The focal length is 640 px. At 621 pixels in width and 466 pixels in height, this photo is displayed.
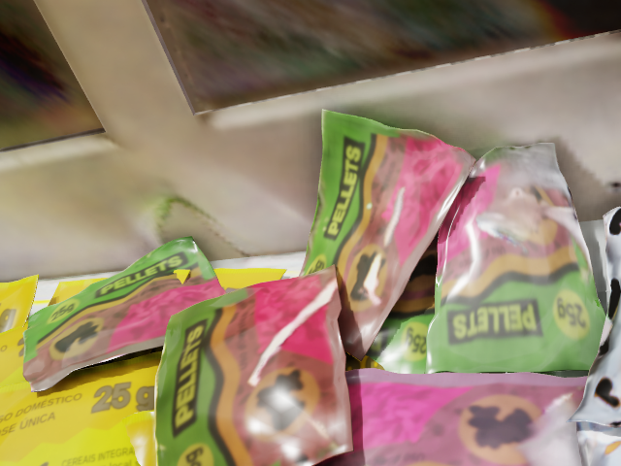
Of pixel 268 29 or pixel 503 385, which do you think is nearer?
pixel 503 385

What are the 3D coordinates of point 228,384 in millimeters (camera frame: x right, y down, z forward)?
(-27, 50, 209)

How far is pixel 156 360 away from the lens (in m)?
0.256

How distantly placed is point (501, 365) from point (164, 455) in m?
0.113

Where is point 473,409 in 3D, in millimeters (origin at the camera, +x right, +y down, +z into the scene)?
(49, 52, 190)

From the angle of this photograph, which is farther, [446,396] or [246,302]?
[246,302]

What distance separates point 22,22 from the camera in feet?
0.851

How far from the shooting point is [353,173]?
24.1 cm

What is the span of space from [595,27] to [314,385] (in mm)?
149

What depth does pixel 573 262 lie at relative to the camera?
219 millimetres

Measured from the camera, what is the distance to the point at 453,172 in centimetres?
23.2

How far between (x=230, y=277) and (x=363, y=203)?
79 millimetres

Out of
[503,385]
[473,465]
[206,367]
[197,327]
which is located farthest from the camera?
[197,327]

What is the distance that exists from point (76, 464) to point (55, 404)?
0.031m

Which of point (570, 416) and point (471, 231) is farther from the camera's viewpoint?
point (471, 231)

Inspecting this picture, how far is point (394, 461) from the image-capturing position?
18.2 centimetres

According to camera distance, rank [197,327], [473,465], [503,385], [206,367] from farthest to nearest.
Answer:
[197,327] → [206,367] → [503,385] → [473,465]

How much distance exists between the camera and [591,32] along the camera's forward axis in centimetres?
21.2

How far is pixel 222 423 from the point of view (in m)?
0.199

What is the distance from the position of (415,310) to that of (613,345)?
0.067 metres

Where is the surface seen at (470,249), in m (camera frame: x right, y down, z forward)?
(0.056, 0.006, 0.224)

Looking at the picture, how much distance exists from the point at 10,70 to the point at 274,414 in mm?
190

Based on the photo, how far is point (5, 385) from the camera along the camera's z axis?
0.254 meters
